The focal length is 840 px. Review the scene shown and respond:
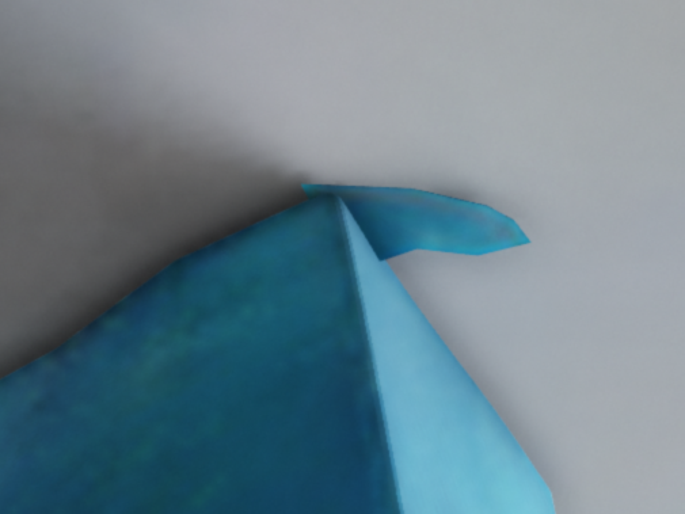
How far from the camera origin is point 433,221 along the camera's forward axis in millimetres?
143

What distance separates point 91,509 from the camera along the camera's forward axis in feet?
0.364

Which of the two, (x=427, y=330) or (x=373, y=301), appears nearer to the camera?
(x=373, y=301)

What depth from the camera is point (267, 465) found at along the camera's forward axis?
0.325 feet

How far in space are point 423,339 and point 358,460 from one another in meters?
0.055

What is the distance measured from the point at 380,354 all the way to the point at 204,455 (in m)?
0.026

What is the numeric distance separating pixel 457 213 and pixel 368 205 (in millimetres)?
15

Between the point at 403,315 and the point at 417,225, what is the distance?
16 millimetres

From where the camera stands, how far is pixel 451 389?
14.6 cm

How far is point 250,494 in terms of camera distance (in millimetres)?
97

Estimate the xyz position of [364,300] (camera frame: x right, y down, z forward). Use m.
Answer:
(0.003, 0.006, 0.118)

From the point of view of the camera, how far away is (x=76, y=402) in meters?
0.137

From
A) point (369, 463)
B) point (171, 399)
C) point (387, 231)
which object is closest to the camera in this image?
point (369, 463)

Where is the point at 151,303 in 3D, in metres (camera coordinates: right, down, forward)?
(-0.033, 0.008, 0.146)

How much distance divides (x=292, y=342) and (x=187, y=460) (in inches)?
0.82

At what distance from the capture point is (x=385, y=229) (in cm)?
14.3

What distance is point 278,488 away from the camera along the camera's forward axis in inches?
3.74

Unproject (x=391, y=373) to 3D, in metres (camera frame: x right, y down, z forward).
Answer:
(0.007, 0.016, 0.112)

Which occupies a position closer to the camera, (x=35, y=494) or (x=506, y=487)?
(x=35, y=494)

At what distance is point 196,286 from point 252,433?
0.042 m

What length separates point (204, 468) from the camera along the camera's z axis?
0.344 ft

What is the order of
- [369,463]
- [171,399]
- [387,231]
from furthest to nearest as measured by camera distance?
1. [387,231]
2. [171,399]
3. [369,463]

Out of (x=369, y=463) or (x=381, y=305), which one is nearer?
(x=369, y=463)
